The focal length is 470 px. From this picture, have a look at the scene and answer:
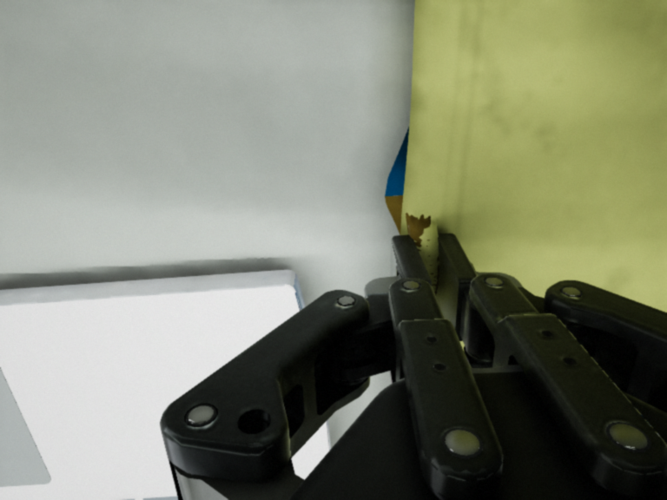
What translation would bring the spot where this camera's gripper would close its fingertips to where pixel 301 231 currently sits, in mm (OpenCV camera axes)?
(-45, -11, 17)

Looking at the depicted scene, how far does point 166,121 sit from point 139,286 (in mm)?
66

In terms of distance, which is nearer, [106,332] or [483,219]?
[483,219]

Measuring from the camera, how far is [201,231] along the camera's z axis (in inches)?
7.38

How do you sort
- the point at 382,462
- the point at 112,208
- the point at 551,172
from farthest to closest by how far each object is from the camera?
the point at 112,208 → the point at 551,172 → the point at 382,462

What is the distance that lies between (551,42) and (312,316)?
4.44 inches

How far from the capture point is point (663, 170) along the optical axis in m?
0.157

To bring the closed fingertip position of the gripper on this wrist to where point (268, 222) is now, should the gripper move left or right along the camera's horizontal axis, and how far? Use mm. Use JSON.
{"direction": "left", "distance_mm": 58}

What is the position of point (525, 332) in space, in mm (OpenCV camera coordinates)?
(40, 17, 97)

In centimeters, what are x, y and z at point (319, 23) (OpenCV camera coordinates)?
(-0.5, -7.6, 15.7)

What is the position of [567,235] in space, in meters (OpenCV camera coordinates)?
(0.085, -0.005, 0.169)

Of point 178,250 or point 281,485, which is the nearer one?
point 281,485

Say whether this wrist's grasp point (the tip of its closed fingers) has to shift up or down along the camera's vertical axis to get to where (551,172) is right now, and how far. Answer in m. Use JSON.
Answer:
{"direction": "up", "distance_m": 0.030}

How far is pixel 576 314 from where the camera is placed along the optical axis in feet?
0.373

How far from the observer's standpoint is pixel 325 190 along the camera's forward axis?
0.181 meters

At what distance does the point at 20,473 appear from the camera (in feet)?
0.722

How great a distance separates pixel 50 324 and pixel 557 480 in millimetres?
186

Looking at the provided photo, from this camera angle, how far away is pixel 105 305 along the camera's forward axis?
18.3 centimetres

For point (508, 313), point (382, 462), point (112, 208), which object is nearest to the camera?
point (382, 462)

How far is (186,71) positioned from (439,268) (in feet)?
0.365

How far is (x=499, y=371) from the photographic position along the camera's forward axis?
97 mm

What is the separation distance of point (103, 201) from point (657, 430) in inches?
7.24

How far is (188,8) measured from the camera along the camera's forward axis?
0.155 meters

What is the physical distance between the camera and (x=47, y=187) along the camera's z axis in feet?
0.588

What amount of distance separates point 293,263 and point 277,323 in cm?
2.5

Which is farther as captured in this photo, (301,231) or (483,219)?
(301,231)

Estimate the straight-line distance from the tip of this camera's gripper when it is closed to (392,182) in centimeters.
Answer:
2.9
